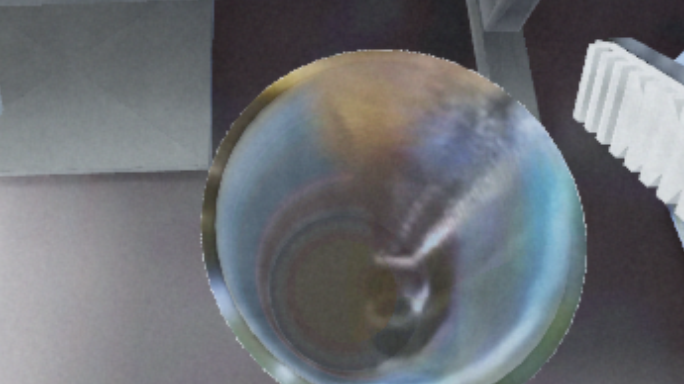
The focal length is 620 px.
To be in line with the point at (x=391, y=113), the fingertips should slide 0.08 metres right.
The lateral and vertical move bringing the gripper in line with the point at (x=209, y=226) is 0.04 metres left and 0.16 metres down.
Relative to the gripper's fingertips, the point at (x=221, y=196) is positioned 0.03 metres left, 0.15 metres down and 0.21 metres forward.
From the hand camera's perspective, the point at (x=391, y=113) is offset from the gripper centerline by 0.14 metres down.
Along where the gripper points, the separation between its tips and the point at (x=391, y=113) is 0.30 metres.
